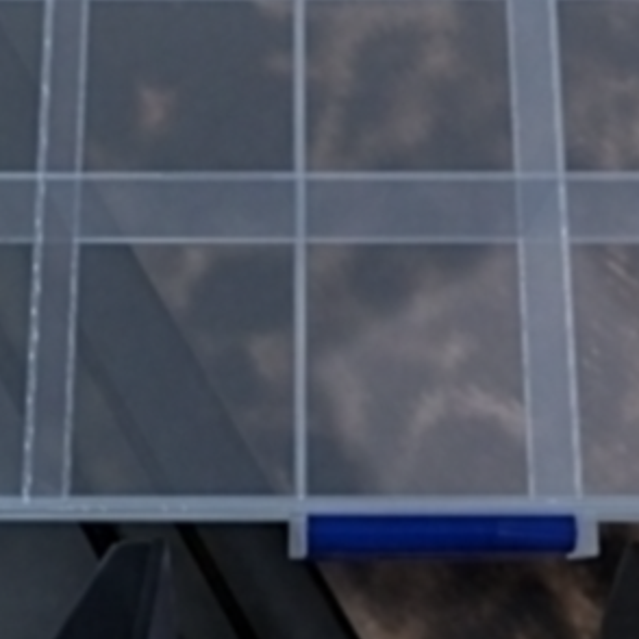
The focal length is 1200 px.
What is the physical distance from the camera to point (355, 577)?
127 mm

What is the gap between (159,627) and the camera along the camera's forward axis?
9.9 centimetres

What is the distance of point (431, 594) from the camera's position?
127mm

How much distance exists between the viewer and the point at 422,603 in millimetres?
127

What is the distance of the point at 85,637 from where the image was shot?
0.294 ft
